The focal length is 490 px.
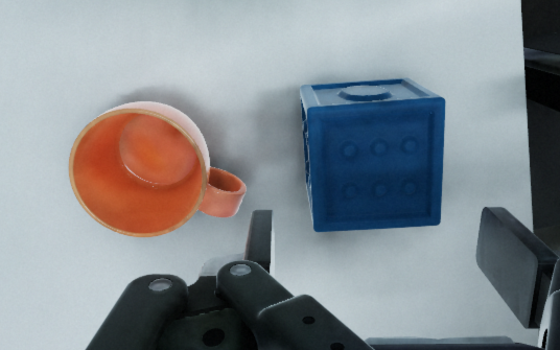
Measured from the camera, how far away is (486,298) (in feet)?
0.919

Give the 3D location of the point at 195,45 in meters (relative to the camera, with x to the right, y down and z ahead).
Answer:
(-0.040, -0.061, 0.230)

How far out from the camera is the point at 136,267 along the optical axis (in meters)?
0.271

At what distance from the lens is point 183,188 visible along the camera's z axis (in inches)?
9.65

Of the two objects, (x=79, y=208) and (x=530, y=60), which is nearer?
(x=79, y=208)

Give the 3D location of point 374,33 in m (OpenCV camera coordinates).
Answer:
(0.045, -0.067, 0.229)

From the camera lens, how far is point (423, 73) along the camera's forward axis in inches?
9.29

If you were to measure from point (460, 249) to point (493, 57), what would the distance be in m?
0.104

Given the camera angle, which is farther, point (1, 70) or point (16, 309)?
point (16, 309)

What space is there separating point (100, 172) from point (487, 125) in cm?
19.2

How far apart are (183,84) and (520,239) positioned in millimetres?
165

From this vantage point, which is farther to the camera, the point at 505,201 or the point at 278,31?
the point at 505,201

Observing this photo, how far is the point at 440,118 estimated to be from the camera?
0.188 m

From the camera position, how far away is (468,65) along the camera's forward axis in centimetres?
23.5

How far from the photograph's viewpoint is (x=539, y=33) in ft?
2.212

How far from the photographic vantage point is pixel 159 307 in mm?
103

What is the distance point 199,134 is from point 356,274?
0.123 meters
